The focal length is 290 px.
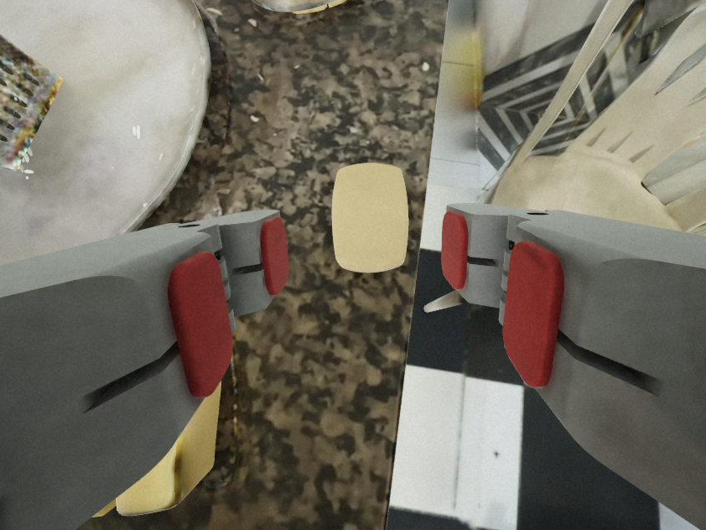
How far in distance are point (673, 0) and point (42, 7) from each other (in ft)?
2.36

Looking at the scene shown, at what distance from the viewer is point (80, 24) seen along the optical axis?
267 mm

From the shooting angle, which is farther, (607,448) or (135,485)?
(135,485)

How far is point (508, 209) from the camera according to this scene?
11.2 centimetres

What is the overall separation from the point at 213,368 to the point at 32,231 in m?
0.26

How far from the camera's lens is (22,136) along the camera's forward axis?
236 millimetres

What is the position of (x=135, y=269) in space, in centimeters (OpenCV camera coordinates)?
(-3.6, 0.1, 5.1)

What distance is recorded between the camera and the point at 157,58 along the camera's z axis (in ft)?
0.84

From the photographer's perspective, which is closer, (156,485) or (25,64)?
(156,485)

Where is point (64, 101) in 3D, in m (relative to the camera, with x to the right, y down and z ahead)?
(-0.235, -0.136, 0.251)

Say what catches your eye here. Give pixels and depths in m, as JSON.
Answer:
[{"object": "beige chair", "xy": [563, 181], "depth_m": 0.613}, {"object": "pale yellow cheese block", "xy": [362, 215], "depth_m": 0.201}]

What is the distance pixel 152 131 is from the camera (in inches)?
9.52

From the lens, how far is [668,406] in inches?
1.58

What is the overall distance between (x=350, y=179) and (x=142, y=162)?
0.17 m

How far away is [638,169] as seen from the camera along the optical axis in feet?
1.95

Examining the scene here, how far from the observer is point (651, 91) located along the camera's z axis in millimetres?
469
